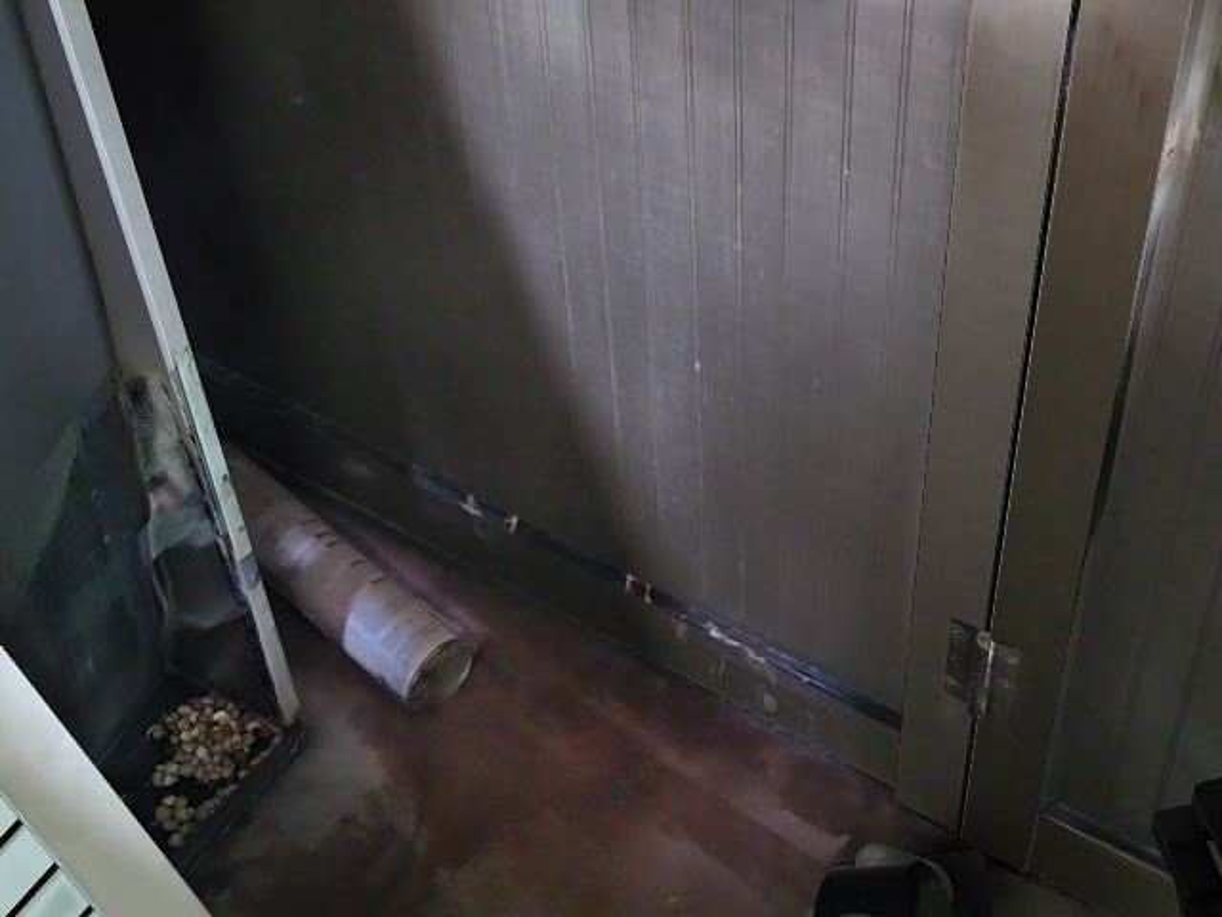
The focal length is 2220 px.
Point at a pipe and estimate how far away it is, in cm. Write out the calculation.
Pixel: (371, 604)
Edges: (296, 607), (349, 544)
Size in the image = √((349 − 296)² + (607 − 544)²) = 82 px
Physical size ≈ 6.0 cm
Distance = focal length × physical size ÷ size in the image = 2220 × 6.0 ÷ 82 = 162.4 cm
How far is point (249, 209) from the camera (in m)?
1.518
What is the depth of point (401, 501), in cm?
165.7
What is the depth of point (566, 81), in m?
1.223
